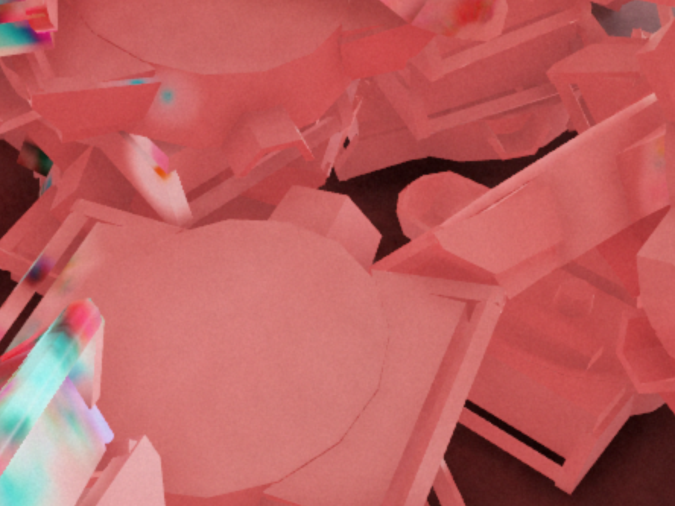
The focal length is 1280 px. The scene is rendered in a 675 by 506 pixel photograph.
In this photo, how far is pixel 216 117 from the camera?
162 mm

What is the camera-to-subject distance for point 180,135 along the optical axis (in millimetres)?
163

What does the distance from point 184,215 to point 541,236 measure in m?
0.047

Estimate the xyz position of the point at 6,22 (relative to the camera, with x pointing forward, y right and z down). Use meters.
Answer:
(0.141, -0.037, -0.026)

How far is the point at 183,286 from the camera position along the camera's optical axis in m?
0.155

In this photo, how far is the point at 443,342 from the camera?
0.480 ft

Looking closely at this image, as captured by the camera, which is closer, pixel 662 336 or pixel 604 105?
pixel 662 336

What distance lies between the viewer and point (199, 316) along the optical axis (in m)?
0.151

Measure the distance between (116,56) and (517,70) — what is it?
3.40 inches

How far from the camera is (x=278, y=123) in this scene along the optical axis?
6.41 inches

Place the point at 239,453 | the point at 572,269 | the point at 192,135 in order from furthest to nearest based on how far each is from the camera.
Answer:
1. the point at 572,269
2. the point at 192,135
3. the point at 239,453

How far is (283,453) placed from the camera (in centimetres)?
13.8

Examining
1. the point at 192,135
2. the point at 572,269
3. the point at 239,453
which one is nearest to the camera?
the point at 239,453

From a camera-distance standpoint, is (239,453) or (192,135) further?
(192,135)

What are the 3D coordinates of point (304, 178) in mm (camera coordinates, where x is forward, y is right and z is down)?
(184, -5, -11)

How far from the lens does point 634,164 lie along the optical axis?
152 millimetres

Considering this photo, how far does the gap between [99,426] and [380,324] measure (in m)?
0.053

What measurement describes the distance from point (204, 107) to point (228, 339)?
3.1 centimetres

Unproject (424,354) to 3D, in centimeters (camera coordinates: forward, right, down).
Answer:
(14.5, 1.0, 1.1)

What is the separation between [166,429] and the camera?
0.465 feet

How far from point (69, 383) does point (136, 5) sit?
0.075 meters

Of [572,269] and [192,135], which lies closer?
[192,135]
